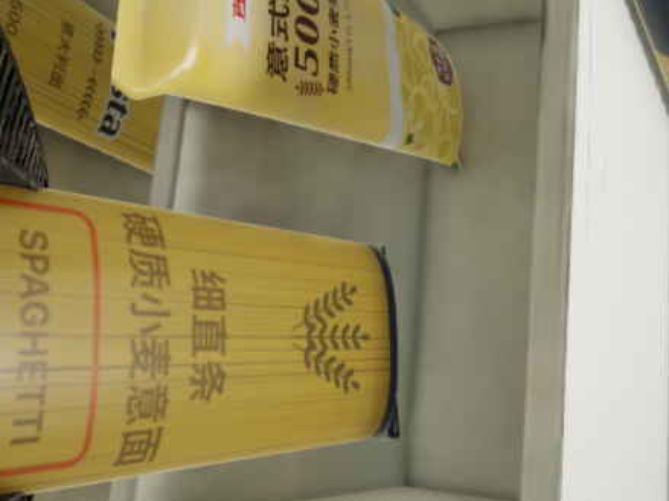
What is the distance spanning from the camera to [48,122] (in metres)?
0.445

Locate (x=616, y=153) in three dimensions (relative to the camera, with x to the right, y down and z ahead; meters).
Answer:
(0.110, -0.038, 0.318)

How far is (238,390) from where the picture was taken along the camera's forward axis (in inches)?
8.48

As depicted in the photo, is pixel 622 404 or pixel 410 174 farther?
pixel 410 174

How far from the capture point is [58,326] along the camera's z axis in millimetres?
174

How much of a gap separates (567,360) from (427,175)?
1.023ft

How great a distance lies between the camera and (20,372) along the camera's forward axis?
16.6 centimetres

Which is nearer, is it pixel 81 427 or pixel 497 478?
pixel 81 427

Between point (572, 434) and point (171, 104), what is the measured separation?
19.8 cm

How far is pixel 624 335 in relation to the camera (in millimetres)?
328

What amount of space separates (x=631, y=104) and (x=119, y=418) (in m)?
0.263

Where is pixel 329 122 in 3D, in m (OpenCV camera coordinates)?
(-0.002, -0.060, 0.378)

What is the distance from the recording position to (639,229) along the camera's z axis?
366 millimetres

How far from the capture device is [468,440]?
496mm

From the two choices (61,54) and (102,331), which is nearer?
(102,331)

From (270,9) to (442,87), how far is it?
18.1 cm

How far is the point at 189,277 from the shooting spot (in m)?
0.206
